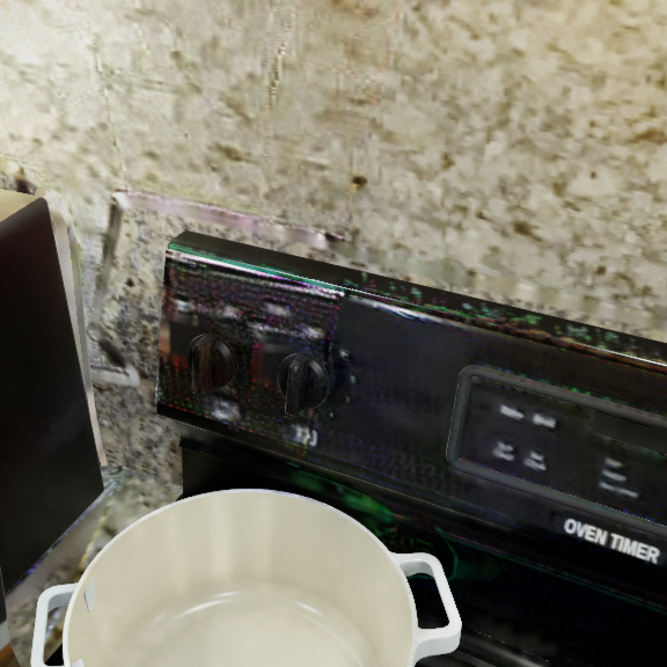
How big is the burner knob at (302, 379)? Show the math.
Physical size ~ 4.4 cm
Opposite edges: (295, 353), (310, 408)
Size in the image = sqrt((310 - 295)**2 + (408 - 353)**2) = 57 px
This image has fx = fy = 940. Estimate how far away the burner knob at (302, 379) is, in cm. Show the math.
Depth = focal length * physical size / size in the image = 940 * 4.4 / 57 = 72.6 cm
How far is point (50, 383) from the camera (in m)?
0.871
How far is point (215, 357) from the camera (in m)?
0.721
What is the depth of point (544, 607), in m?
0.750
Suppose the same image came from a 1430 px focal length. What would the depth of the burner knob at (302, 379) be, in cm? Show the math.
Depth = focal length * physical size / size in the image = 1430 * 4.4 / 57 = 110.4 cm
